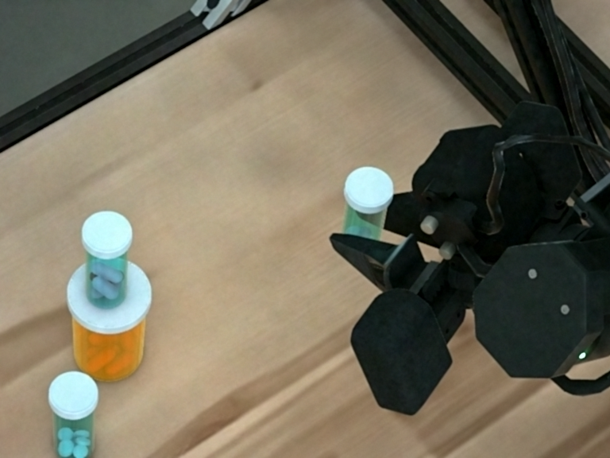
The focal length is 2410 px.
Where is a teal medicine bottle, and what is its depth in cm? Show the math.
Location: (98, 277)
Endpoints: (85, 279), (126, 279)
Size in pixels = 126 - 85 = 41 px
Physical size ~ 2.2 cm
Depth = focal length * physical size / size in pixels = 2410 * 2.2 / 41 = 129.3 cm
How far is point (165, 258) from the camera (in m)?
1.412
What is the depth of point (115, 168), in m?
1.442
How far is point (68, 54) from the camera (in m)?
2.492
